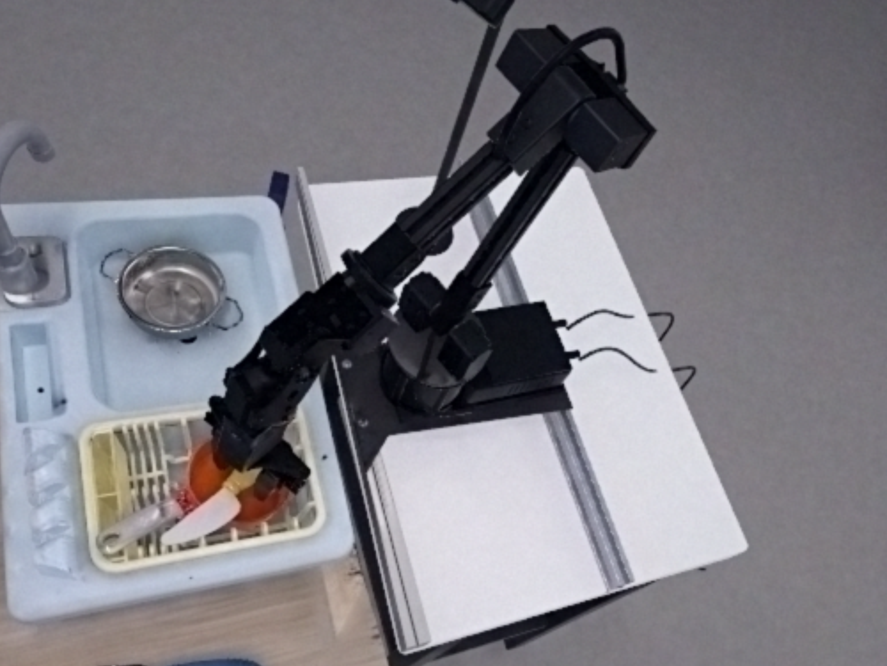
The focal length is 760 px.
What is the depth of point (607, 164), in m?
0.49
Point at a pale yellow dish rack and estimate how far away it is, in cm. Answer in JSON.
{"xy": [94, 455], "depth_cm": 63.7}
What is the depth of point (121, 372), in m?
0.74
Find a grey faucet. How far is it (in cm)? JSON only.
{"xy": [18, 269], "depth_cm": 64.5}
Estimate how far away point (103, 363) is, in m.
0.73
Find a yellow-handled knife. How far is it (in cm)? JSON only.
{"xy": [219, 512], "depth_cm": 65.0}
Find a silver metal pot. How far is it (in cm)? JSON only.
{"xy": [181, 302], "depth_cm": 78.3}
